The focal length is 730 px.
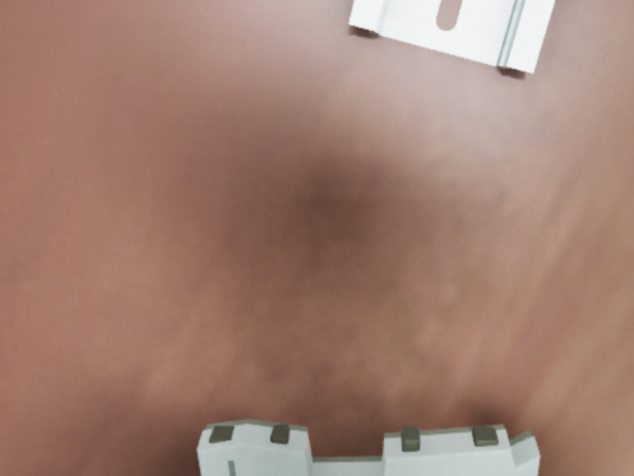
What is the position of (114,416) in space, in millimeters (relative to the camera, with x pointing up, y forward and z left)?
(-38, 160, 44)

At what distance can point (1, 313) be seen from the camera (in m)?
0.157

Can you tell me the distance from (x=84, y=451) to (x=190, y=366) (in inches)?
1.22

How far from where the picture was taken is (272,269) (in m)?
0.151

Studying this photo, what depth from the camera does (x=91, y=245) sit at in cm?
15.3

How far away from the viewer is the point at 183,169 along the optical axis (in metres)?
0.148

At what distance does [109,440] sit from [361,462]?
0.080 m

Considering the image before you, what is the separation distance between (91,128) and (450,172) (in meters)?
0.072

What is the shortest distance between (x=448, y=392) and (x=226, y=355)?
0.048 meters

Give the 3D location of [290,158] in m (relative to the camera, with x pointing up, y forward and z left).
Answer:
(0.016, 0.147, 0.005)

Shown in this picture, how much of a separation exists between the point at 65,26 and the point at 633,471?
0.489 feet

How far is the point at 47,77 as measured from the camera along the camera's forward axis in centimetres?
14.7

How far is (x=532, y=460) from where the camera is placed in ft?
0.310

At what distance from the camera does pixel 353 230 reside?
0.149m

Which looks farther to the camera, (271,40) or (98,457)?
(98,457)

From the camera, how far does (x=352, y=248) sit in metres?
0.149

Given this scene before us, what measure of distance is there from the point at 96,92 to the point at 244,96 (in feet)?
0.095

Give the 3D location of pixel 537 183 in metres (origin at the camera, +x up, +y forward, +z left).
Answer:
(0.011, 0.144, -0.044)

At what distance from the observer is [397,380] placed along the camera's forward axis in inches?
6.08

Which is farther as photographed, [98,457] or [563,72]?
[98,457]
